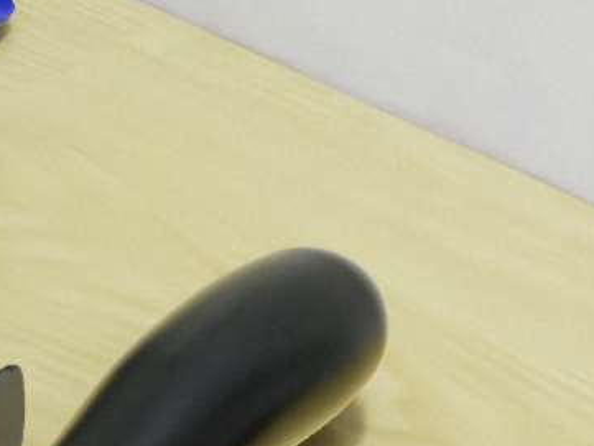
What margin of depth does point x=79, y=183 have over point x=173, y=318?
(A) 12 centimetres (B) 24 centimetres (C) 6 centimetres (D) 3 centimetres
(A) 12 centimetres

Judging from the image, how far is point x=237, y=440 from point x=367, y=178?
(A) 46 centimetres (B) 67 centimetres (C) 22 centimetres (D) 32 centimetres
(C) 22 centimetres

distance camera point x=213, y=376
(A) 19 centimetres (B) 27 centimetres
(B) 27 centimetres

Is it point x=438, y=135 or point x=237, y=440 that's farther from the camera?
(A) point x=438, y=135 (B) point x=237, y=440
(A) point x=438, y=135

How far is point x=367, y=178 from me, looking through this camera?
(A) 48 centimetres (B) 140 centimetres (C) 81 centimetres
(A) 48 centimetres

